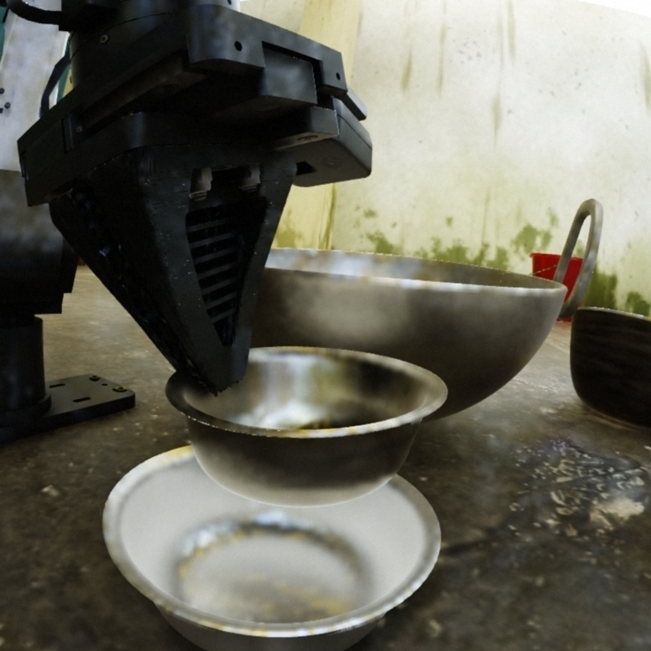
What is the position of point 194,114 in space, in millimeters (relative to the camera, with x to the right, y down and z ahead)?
(-34, -53, 96)

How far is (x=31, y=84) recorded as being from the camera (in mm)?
202

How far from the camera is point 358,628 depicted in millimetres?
96

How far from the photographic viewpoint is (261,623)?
81 millimetres

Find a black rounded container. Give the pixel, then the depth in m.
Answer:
(604, 359), 0.334 m

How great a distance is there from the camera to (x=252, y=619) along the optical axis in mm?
118

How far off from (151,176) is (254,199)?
0.158 feet

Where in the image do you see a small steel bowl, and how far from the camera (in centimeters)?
[327, 454], 9.0 centimeters

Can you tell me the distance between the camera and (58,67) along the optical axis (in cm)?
16.1

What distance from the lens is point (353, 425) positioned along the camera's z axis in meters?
0.15

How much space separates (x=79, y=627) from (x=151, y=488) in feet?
0.20

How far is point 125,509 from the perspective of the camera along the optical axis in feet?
0.40

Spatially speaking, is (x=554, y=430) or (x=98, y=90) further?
(x=554, y=430)

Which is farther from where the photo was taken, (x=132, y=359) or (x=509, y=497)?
(x=132, y=359)

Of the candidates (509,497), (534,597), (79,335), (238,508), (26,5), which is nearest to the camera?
(26,5)

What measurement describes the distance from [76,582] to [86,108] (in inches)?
6.13

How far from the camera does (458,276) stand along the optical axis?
419mm

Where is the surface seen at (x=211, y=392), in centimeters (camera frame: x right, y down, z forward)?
(-3.7, 2.1, 13.4)

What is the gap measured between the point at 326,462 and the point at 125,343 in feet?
1.59
